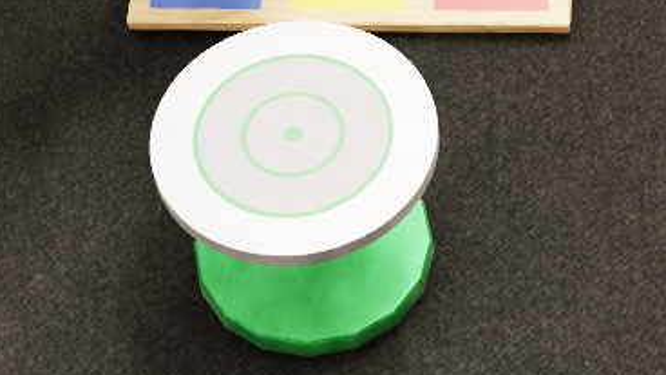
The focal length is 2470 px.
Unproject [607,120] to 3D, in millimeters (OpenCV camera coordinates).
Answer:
(125, -30, 1127)

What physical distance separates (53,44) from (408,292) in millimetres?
233

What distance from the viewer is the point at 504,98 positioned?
3.740 ft

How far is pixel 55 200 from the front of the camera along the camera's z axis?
44.52 inches

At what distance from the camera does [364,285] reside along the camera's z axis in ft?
3.515

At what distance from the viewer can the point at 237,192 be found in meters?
1.007

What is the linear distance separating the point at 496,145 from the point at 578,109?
0.137ft

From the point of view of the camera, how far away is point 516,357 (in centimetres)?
106.0

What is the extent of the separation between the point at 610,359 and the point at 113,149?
10.03 inches

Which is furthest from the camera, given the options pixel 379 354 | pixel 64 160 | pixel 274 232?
pixel 64 160

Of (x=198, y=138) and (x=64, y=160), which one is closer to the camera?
(x=198, y=138)

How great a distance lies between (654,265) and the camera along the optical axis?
108.1 centimetres

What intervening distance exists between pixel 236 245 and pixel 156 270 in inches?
4.66

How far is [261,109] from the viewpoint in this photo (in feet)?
3.381

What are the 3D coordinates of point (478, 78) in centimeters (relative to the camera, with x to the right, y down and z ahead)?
(6.8, -5.0, 114.8)

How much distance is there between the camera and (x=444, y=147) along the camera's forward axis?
1.127 metres
